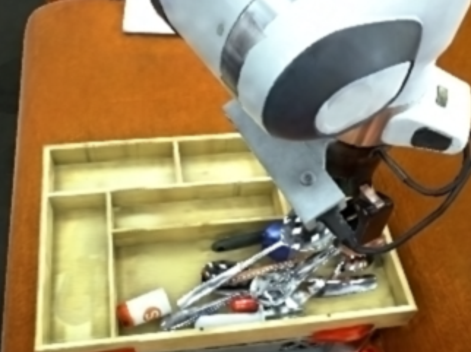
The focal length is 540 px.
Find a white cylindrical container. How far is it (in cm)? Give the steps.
Location: (154, 310)
Edge pixels: (118, 317), (168, 299)
Span in pixels = sqrt((168 - 118)^2 + (317 - 299)^2) = 53 px
True span ≈ 6.0 cm
Depth = focal length * true span / span in pixels = 540 * 6.0 / 53 = 61.1 cm
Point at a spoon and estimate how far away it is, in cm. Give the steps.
Location: (280, 284)
Edge pixels: (253, 298), (327, 261)
Span in pixels = sqrt((327 - 253)^2 + (298 - 261)^2) = 83 px
True span ≈ 10.4 cm
Depth = focal length * true span / span in pixels = 540 * 10.4 / 83 = 67.7 cm
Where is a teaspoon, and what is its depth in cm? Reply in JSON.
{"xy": [304, 294], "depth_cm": 65.7}
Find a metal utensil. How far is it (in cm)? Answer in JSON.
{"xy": [290, 237], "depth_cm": 66.1}
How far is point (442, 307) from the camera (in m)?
0.644
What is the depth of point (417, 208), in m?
0.707
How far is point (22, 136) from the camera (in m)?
1.012
